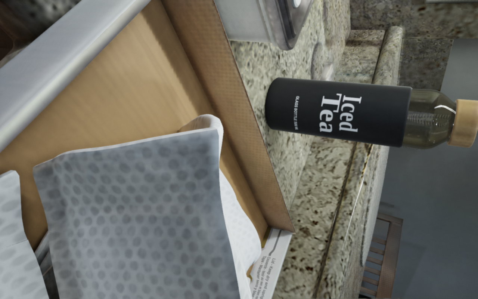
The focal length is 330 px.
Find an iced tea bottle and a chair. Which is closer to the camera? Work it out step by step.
Iced tea bottle: at (297, 105), depth ~ 39.8 cm
Chair: at (392, 241), depth ~ 147.8 cm
Compare the depths: 39.8 < 147.8
Closer to the camera: iced tea bottle
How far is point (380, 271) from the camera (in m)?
1.442
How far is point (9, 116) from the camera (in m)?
0.123
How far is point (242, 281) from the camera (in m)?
0.142
